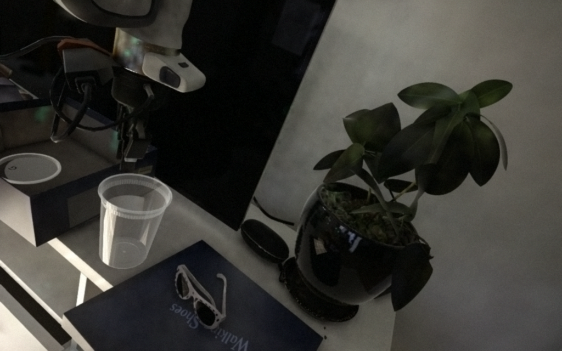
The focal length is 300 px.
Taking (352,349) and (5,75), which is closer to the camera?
(352,349)

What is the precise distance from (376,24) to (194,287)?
697 mm

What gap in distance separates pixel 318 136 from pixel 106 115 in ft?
1.87

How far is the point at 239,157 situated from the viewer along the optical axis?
67.1cm

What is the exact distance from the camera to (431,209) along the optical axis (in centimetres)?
78.0

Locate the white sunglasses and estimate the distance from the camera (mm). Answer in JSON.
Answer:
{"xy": [211, 318], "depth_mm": 473}

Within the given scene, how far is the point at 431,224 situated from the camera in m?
0.79

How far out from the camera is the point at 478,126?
1.310 ft

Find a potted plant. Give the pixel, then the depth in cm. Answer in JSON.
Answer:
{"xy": [336, 241], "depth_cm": 52.2}

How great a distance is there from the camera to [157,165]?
0.77 metres

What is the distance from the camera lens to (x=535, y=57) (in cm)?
62.4

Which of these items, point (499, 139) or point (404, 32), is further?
point (404, 32)

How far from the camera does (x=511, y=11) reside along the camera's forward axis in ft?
2.03

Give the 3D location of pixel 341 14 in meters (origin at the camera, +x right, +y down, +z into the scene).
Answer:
(0.148, -0.394, 0.744)

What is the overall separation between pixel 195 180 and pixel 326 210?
34.9cm

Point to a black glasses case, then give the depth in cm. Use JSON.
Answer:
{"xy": [273, 239], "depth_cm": 70.0}

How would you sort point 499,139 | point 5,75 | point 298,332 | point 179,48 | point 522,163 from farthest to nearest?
point 5,75
point 522,163
point 298,332
point 179,48
point 499,139

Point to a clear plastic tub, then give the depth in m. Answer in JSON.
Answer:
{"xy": [136, 209], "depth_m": 0.599}

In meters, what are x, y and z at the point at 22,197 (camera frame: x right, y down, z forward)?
(-0.409, 0.035, 0.482)

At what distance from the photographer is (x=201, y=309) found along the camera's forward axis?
0.48m

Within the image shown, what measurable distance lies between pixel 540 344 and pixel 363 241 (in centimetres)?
65.2
